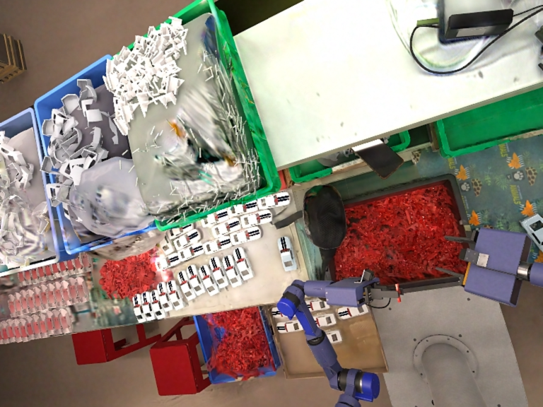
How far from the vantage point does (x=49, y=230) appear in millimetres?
1009

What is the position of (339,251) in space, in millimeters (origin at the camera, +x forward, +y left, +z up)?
(1078, -244, -173)

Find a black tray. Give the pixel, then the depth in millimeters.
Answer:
(462, 227), 889 millimeters

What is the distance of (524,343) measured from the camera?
4.949 feet

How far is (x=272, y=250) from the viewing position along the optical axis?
46.87 inches

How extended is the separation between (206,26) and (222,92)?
16.7 centimetres

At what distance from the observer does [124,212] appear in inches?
31.55

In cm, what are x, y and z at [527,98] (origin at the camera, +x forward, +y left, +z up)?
(84.9, -71.9, 29.5)

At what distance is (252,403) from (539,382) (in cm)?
161.9

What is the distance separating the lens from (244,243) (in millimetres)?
1232

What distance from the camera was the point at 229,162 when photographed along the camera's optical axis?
0.68 meters

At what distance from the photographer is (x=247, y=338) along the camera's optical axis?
1.44m

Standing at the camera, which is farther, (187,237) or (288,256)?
(187,237)

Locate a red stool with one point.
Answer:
(170, 362)

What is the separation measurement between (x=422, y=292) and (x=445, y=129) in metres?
0.80

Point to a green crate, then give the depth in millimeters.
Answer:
(273, 185), 769 millimeters

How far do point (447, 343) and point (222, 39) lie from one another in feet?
4.91

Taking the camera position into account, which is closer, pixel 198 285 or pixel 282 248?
pixel 282 248

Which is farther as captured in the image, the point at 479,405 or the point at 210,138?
the point at 479,405

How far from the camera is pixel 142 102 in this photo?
2.346 ft

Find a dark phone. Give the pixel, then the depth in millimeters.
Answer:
[374, 158], 879 millimeters
